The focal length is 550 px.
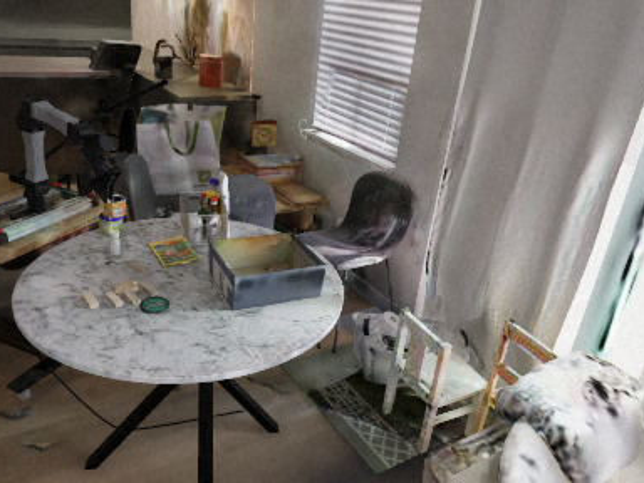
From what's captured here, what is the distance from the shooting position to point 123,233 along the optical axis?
2.069 meters

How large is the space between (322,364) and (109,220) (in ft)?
4.036

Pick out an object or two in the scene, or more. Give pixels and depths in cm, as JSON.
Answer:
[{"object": "clear box", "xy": [197, 230], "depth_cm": 201.5}, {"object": "dark grey storage box", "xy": [252, 260], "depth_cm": 192.7}, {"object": "chair", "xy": [373, 203], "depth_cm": 299.0}, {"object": "clock", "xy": [260, 138], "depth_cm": 386.2}]

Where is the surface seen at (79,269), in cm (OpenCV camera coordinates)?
(-80.2, 9.1, 179.3)

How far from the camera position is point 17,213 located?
6.957ft

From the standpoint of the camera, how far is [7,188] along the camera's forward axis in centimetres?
243.4

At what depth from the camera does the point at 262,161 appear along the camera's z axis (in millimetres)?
3609

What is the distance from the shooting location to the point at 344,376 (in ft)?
8.554

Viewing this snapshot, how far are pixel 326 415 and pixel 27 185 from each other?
5.009ft

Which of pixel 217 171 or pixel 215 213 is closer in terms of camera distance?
pixel 215 213

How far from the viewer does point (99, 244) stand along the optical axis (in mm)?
1973

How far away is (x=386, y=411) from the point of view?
2.392m

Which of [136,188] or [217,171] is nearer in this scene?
[136,188]

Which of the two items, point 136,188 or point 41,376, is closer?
point 41,376

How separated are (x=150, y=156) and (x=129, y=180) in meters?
0.526

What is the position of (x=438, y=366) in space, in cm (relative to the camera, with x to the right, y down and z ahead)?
(42.7, 45.9, 203.5)

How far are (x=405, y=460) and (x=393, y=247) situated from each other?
1068mm

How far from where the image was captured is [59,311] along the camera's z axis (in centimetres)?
156.3
